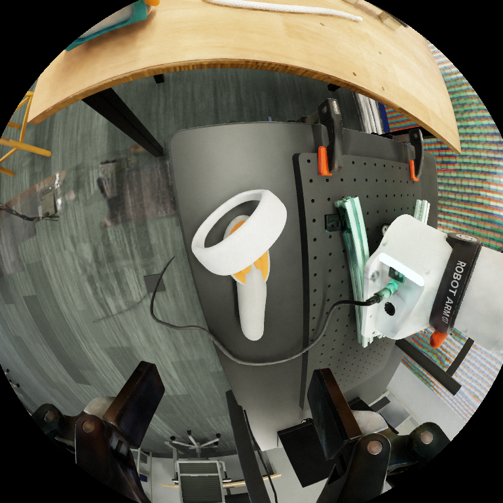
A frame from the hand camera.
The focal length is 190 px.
Operator: How much should the claw move across and up or down to aim at the controller at pixel <267, 221>, in centimetres? Format: JSON Positive means right and up.
Robot: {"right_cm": 2.1, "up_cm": 6.8}
Operator: The controller at pixel <267, 221> — depth, in centimetres? Format: JSON
Robot: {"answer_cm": 14.3}
Operator: Is the spot at pixel <328, 225> still farther away than 10 cm along the line the tool tip is pointing? Format: JSON
Robot: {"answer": true}
Operator: Does the spot at pixel <313, 342> lie left or right of the jaws? Format: JSON
Robot: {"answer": "right"}
Operator: What left-right shift would put the TCP in line with the spot at pixel <357, 163>, in centimetres? Format: JSON Use signs: + is right.
Robot: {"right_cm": 16.3}
